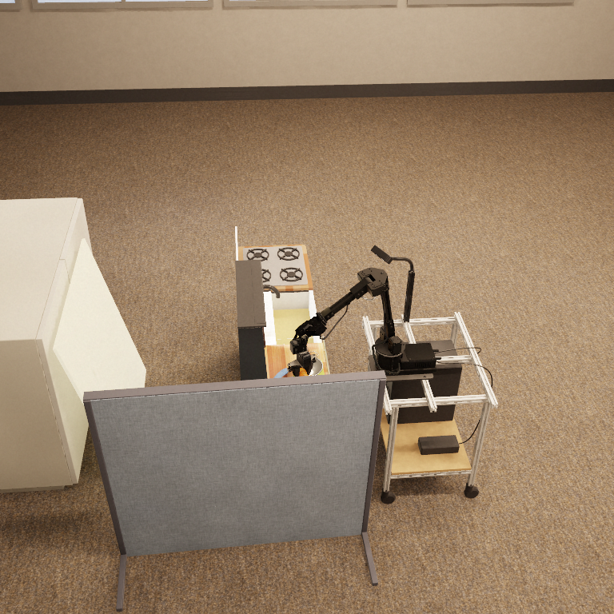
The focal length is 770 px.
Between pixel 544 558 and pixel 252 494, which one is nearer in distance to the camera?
pixel 252 494

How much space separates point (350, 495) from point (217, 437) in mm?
535

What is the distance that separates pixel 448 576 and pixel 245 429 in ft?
2.92

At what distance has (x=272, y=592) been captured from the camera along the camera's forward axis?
246.5 centimetres

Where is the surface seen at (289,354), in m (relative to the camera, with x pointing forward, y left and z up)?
(2.605, 0.061, -0.162)

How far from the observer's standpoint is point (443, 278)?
3910 millimetres

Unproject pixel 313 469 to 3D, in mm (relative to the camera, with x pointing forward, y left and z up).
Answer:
(2382, -21, -506)

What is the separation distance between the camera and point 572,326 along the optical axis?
3.61 metres

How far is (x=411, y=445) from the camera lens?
9.041 feet

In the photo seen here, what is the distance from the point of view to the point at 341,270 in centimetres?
395.5

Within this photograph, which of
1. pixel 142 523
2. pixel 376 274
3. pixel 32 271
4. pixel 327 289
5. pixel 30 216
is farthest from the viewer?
pixel 327 289

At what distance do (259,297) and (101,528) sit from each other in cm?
105.6

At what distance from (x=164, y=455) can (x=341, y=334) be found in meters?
1.44

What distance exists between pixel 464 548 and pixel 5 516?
160.1 cm

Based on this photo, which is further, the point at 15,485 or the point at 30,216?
the point at 30,216

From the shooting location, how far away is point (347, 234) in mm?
4241

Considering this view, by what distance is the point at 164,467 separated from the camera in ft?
7.51

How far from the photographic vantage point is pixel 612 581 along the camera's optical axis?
8.253 feet

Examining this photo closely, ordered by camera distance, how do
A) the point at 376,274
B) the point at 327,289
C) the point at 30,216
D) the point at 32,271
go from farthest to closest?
the point at 327,289, the point at 30,216, the point at 32,271, the point at 376,274

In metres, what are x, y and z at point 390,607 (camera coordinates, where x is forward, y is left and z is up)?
(2.430, -0.265, -0.953)

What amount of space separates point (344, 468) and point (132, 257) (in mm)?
2074

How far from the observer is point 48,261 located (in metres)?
2.69

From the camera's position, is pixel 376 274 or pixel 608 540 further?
pixel 608 540
